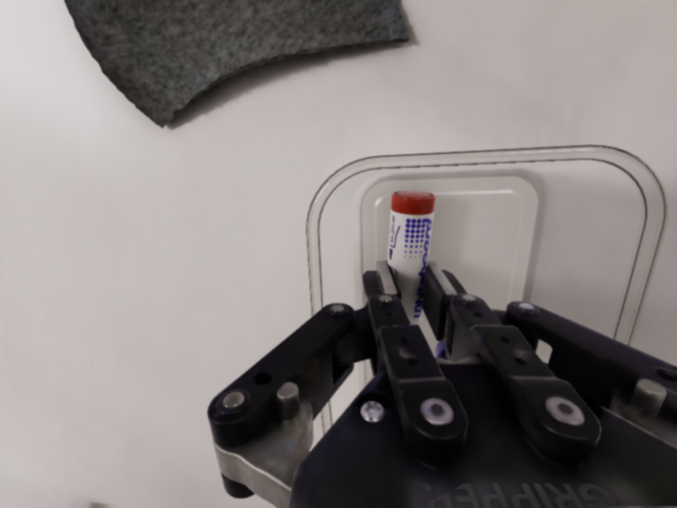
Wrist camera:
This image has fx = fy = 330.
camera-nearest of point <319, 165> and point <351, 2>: point <351, 2>
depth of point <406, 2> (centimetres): 13.1
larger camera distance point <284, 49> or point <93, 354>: point <93, 354>
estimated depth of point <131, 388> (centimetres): 23.9
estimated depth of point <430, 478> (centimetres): 6.3
